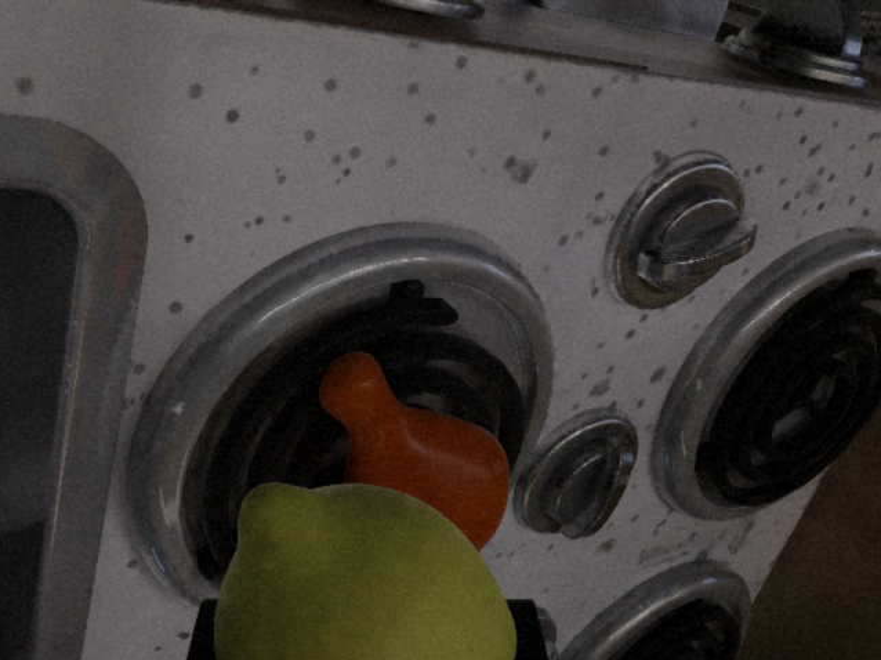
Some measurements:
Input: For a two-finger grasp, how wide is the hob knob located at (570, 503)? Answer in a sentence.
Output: The breadth of the hob knob located at (570, 503) is about 1.0 inches.
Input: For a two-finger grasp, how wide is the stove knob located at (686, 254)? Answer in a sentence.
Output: The breadth of the stove knob located at (686, 254) is about 1.3 inches.
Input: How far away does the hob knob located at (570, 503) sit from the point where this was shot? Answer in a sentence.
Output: The estimated depth of the hob knob located at (570, 503) from the camera is 13.0 inches.
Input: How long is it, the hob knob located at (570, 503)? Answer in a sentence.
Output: The actual length of the hob knob located at (570, 503) is close to 1.5 inches.
